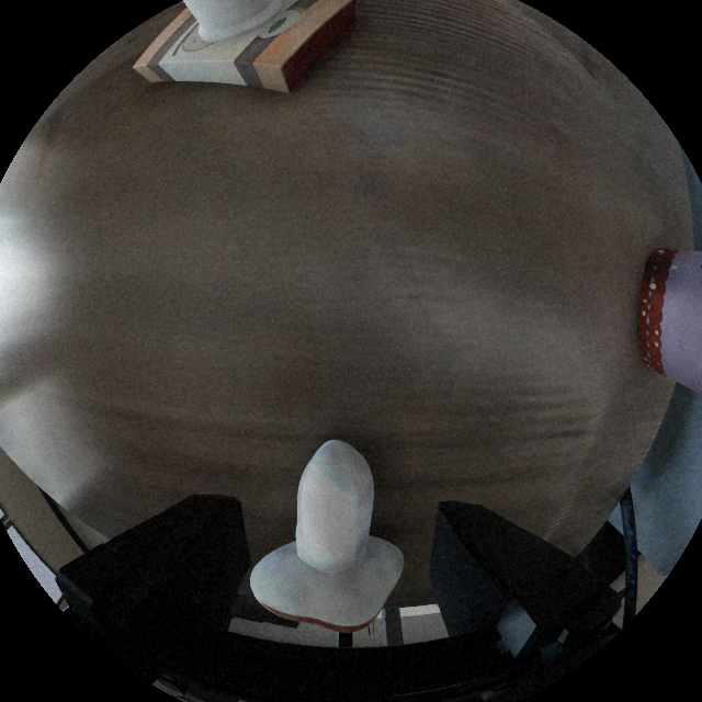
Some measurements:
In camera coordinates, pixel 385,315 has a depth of 7.6cm.
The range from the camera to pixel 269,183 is 6.5cm.
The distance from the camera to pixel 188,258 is 7.1cm.
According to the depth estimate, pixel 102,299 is 7.4cm from the camera.
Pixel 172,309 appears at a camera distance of 7.5cm.
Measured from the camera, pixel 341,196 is 6.7cm away.
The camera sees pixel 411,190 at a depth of 6.6cm.
